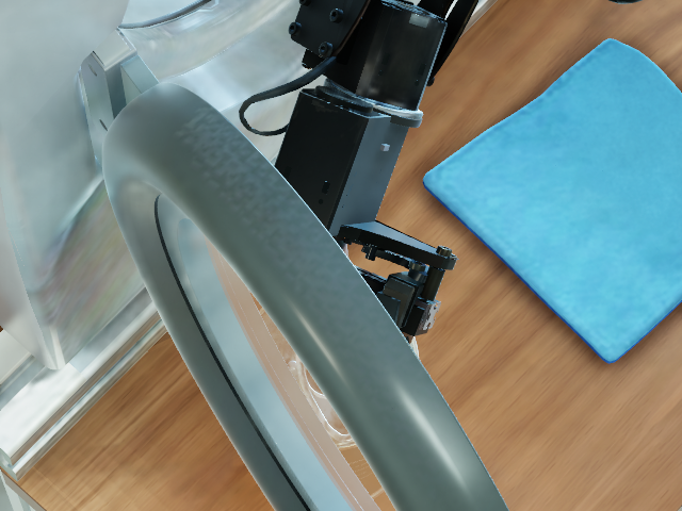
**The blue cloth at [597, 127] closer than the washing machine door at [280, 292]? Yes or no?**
No

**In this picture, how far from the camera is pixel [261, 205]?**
78.5 cm

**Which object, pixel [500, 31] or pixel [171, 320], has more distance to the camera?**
Pixel [500, 31]

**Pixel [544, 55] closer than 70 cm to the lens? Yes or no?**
No

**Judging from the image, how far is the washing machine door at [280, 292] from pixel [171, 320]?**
19.6 cm

